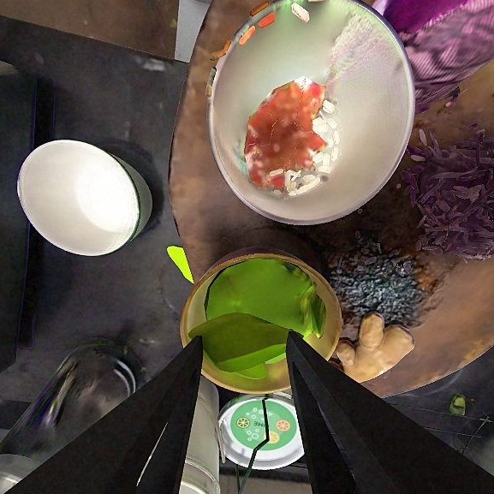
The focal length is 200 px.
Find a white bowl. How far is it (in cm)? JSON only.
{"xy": [362, 71], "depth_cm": 11.8}
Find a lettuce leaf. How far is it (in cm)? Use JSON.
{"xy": [226, 340], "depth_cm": 10.2}
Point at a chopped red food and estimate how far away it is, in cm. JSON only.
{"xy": [288, 134], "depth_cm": 14.4}
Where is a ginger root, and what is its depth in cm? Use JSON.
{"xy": [372, 349], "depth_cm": 19.5}
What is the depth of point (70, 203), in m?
0.23
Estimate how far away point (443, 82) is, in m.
0.13
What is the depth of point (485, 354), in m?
0.32
